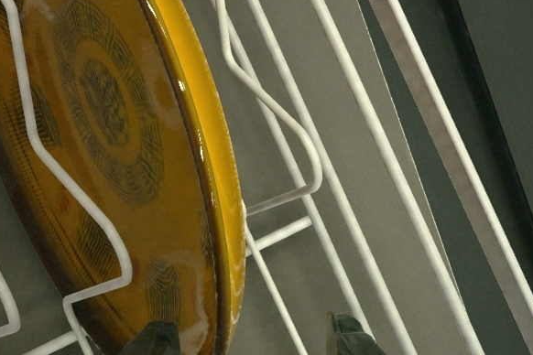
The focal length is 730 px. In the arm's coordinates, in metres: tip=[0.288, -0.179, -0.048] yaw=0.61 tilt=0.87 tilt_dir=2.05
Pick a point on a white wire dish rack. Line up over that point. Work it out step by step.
White wire dish rack: pixel (271, 43)
Spot straight below the gripper: (238, 297)
Error right in the image ≈ 0.018 m
Error up in the image ≈ 0.066 m
Image right, in the arm's axes = (cos(yaw), sin(yaw)) = (cos(0.61), sin(0.61)) = (0.820, 0.573)
Image up, in the arm's axes = (-sin(yaw), cos(yaw)) = (-0.573, 0.820)
Move = error right * image right + error up * image up = 0.018 * (0.820, 0.573) + 0.066 * (-0.573, 0.820) = (-0.023, 0.064) m
Target = tip + move = (0.288, -0.179) + (-0.023, 0.064) = (0.265, -0.115) m
Length of the move = sqrt((-0.023)^2 + 0.064^2) = 0.068 m
Lined up before moving (within 0.02 m)? 0.068 >= 0.02, so no
